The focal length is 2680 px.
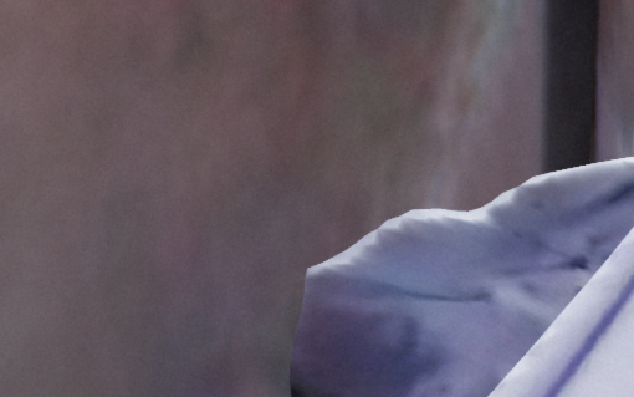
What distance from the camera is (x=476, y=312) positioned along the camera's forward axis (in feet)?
2.88

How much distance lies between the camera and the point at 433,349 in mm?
865

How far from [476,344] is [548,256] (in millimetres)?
89

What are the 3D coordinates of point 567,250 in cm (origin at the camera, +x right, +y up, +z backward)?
(8.9, -1.9, -95.5)

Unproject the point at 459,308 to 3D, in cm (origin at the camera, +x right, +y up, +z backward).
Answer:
(4.7, -3.6, -87.8)

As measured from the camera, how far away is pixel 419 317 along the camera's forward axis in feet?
2.87

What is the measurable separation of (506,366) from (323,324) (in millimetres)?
61

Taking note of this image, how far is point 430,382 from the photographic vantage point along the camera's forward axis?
860 millimetres

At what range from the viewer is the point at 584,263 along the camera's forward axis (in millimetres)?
951

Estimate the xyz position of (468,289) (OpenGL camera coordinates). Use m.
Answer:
(0.050, -0.030, -0.894)

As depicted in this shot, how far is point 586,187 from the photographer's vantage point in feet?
3.22

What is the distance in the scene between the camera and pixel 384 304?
0.88 metres

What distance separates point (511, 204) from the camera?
0.97 m

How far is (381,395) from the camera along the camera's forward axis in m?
0.86
